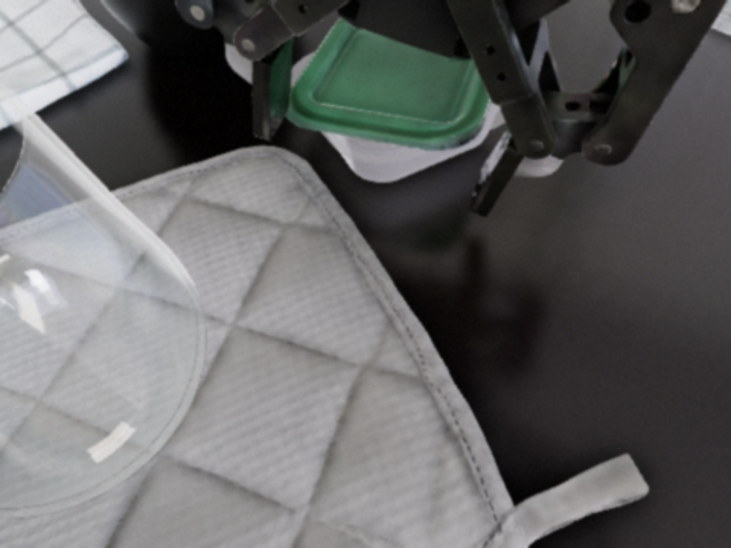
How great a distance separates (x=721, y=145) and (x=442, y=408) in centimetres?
19.0

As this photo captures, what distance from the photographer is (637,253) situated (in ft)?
0.729

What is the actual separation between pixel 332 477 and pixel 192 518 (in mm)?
44

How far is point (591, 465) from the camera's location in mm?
176

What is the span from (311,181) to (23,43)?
0.737 feet

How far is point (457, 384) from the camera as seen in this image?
0.631ft

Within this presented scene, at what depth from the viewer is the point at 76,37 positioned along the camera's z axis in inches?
12.19

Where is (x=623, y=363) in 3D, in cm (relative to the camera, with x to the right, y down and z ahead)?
(9.1, 3.2, 19.5)

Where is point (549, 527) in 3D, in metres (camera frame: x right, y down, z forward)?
(0.053, 0.073, 0.157)

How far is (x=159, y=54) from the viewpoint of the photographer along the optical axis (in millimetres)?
320

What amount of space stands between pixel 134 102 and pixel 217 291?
156 millimetres

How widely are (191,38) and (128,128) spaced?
0.212 feet

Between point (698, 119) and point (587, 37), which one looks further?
point (587, 37)

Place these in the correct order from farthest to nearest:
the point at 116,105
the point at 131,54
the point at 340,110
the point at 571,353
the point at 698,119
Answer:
the point at 131,54
the point at 116,105
the point at 698,119
the point at 340,110
the point at 571,353

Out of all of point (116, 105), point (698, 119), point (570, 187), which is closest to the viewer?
point (570, 187)

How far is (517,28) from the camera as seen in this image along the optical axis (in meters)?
0.149

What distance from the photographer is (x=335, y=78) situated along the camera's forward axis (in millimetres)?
240

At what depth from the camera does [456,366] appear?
0.196 m

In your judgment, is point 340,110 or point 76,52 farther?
point 76,52

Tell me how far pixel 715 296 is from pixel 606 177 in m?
0.068

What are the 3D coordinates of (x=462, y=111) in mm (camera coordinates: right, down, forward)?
(39, -67, 221)

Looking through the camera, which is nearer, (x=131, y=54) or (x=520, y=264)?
(x=520, y=264)

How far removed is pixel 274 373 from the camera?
184 mm
